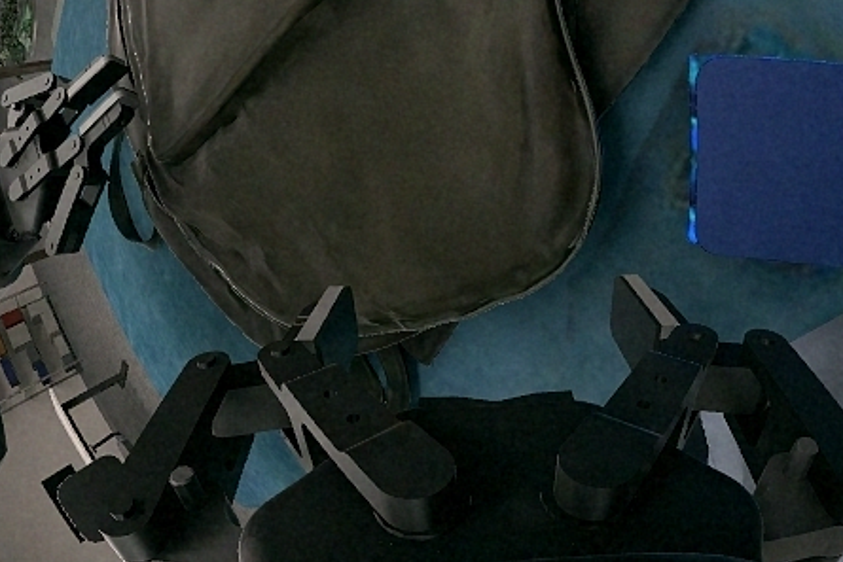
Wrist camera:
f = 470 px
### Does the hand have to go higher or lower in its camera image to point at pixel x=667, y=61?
Needs to go up.

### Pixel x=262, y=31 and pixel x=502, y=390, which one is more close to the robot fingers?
It's pixel x=502, y=390 that's closer.

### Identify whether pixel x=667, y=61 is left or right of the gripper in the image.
Right for pixel x=667, y=61.

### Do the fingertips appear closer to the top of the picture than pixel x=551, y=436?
Yes.

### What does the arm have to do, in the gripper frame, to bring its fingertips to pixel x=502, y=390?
It's 14 millimetres right, 81 millimetres down and 58 millimetres forward in the gripper's frame.

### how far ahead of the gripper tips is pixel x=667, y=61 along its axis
26 millimetres forward.

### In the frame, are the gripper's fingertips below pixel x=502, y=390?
No.

